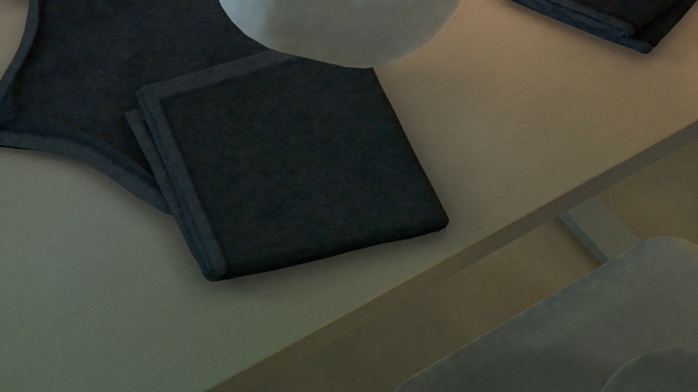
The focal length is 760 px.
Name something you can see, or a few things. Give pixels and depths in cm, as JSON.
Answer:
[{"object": "folded black towel", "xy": [236, 191], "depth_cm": 46.4}]

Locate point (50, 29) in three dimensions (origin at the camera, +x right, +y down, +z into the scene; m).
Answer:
(-0.222, -0.124, 0.565)

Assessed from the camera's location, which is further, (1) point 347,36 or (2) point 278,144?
(2) point 278,144

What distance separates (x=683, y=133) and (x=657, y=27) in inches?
3.33

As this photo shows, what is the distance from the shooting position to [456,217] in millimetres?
465

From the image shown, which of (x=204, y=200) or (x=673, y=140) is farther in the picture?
(x=673, y=140)

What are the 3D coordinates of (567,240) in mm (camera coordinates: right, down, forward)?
(374, 77, 1301)

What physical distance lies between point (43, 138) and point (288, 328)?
218 millimetres

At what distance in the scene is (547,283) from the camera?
1.257m

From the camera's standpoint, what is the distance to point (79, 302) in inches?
17.50

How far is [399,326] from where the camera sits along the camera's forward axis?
48.31 inches

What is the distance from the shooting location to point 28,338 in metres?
0.433

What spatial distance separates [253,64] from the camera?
51.1cm

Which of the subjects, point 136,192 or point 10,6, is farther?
point 10,6

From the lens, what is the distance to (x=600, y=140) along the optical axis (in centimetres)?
49.3

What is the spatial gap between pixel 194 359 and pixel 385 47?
239 millimetres

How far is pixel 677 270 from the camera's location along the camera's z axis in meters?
0.942

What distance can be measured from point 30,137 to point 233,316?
0.644ft
